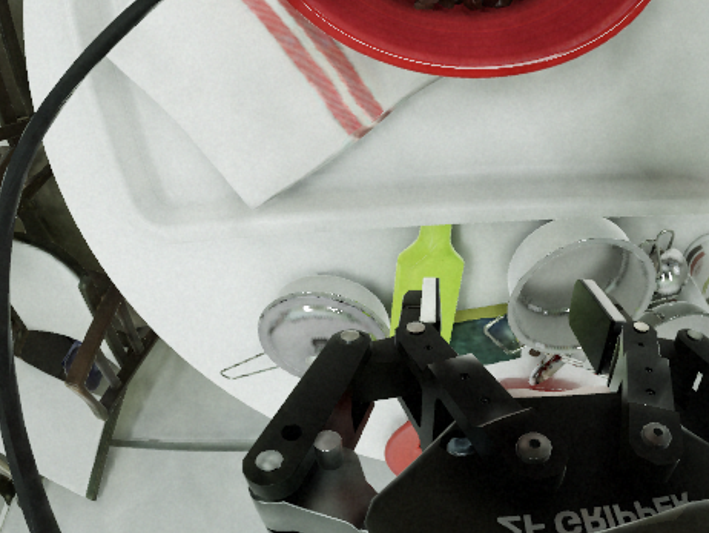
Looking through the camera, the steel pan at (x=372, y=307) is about 281 millimetres away.
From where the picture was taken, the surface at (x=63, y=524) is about 875 millimetres away.
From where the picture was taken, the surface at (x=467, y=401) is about 81 millimetres away.
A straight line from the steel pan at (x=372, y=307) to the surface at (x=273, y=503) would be 211 millimetres long.
